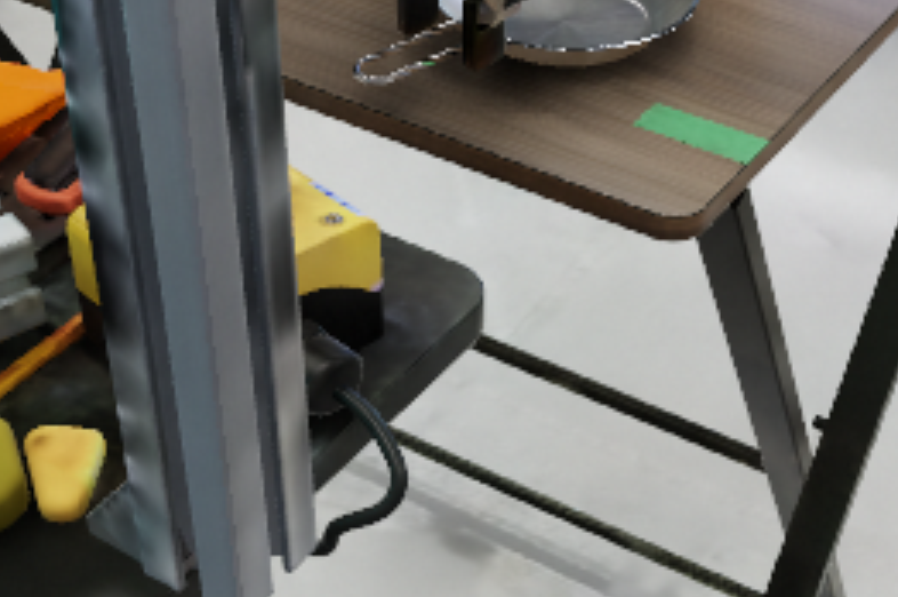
the yellow toy located at (53, 475) width (real)	0.021 metres
the yellow toy located at (53, 475) distance from viewpoint	0.556 metres
